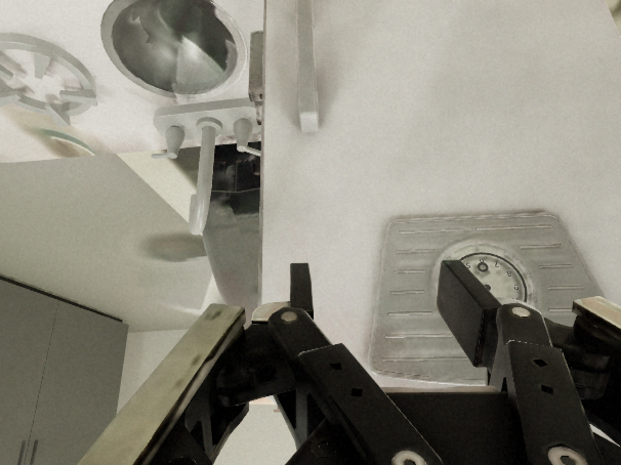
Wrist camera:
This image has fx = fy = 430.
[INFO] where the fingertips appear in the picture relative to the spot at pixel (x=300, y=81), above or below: below
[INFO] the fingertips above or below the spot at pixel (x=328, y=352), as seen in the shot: above
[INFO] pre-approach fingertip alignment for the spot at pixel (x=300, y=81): left by 26 millimetres, then up by 74 millimetres
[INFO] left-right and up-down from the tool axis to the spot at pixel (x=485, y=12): right by 112 millimetres, then up by 122 millimetres
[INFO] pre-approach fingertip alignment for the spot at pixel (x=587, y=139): right by 154 millimetres, then up by 39 millimetres
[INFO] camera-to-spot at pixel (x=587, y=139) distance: 269 millimetres
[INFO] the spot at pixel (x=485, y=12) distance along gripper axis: 203 millimetres
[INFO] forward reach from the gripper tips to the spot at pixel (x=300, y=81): 147 millimetres
